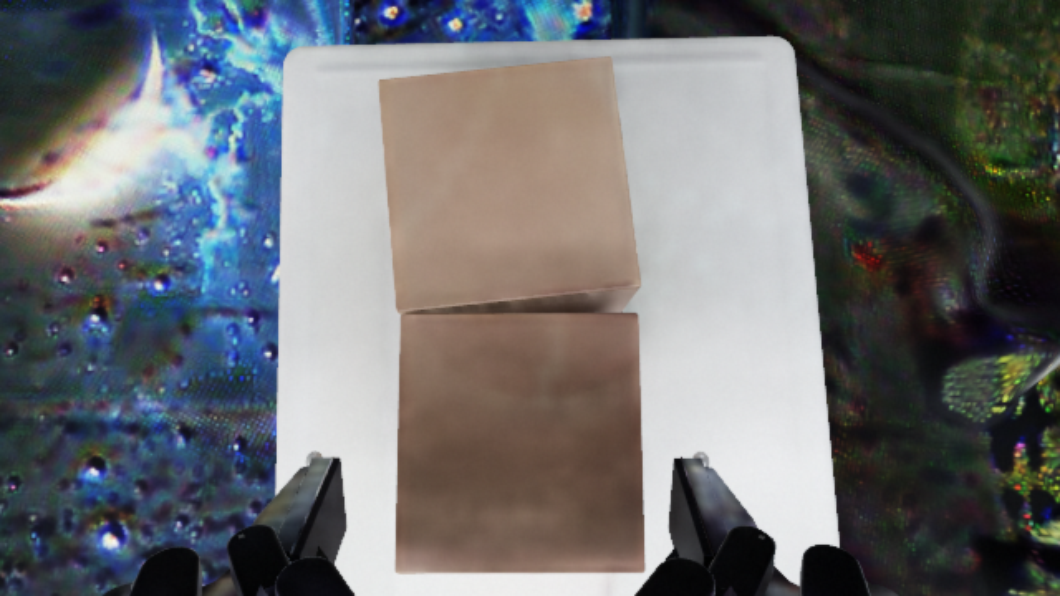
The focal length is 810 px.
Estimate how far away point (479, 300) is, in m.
0.19
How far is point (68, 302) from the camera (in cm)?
45.4
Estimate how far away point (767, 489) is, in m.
0.24
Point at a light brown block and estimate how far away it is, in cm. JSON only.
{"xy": [547, 431], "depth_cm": 18.6}
